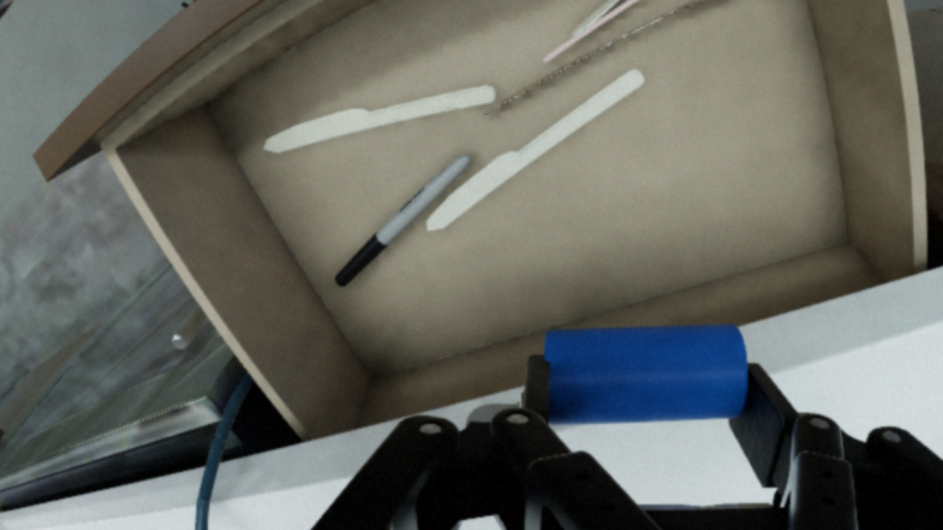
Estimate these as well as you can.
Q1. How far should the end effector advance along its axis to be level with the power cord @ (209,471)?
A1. Approx. 8.3 cm

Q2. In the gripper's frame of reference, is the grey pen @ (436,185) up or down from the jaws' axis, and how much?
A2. Up: 3.9 cm

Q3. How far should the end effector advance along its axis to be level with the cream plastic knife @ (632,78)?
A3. Approx. 18.8 cm

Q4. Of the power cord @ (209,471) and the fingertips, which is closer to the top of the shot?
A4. The fingertips

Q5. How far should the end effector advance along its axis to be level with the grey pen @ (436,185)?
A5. Approx. 20.0 cm

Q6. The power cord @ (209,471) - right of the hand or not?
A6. No

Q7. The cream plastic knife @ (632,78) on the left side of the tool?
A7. No

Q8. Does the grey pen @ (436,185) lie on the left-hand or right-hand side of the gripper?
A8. Left

